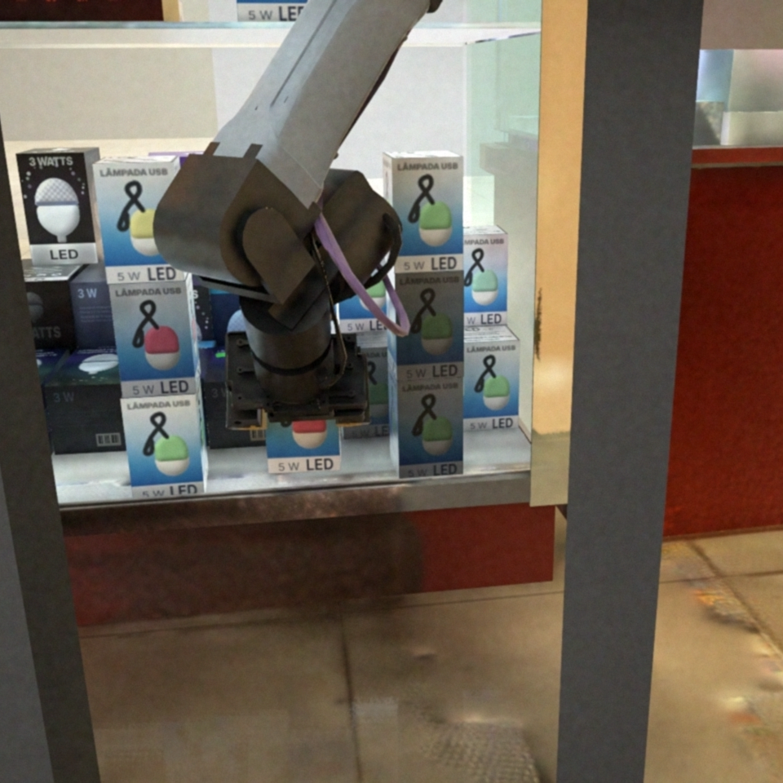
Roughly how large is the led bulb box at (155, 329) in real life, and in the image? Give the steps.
Real span ≈ 9.5 cm
Edges: (150, 282), (164, 395)
Apparent span = sqrt((164 - 150)^2 + (395 - 282)^2) = 114 px
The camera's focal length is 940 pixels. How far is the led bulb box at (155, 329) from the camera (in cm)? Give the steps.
Depth = focal length * real span / apparent span = 940 * 9.5 / 114 = 78.3 cm
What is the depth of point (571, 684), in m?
0.446
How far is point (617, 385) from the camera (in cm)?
39.5
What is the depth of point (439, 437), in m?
0.842
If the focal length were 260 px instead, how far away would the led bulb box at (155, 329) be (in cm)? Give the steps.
Depth = focal length * real span / apparent span = 260 * 9.5 / 114 = 21.7 cm
